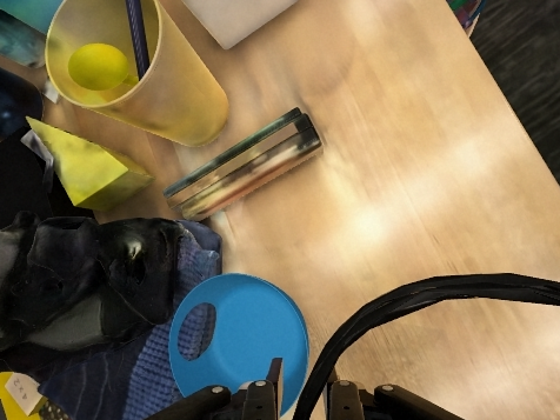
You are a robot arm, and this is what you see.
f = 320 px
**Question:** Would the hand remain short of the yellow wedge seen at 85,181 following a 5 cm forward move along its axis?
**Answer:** Yes

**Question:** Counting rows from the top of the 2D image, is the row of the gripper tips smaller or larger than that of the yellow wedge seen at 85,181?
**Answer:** Larger

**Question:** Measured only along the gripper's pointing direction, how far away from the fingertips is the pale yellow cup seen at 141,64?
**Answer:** 2.2 cm

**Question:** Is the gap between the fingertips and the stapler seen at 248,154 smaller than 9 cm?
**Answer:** No

